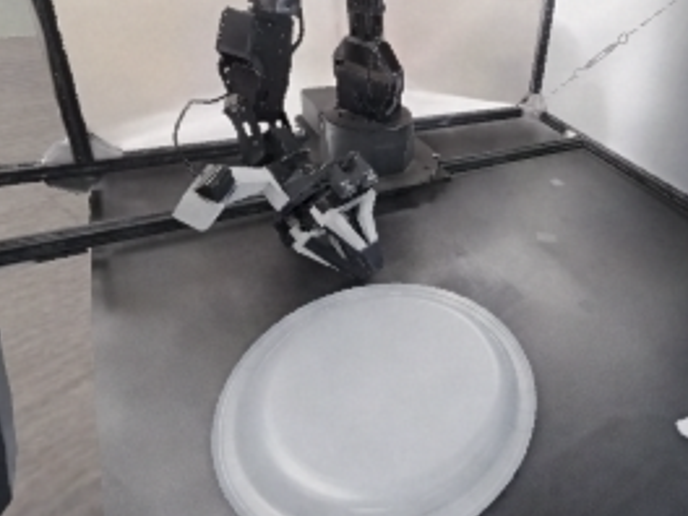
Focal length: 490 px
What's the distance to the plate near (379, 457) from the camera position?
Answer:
16.0 inches
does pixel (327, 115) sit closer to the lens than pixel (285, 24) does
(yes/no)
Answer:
No
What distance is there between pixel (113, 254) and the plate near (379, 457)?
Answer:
15.5 inches
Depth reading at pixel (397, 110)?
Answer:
26.9 inches
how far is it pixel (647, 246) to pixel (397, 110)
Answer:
16.0 inches
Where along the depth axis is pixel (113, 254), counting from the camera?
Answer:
25.9 inches
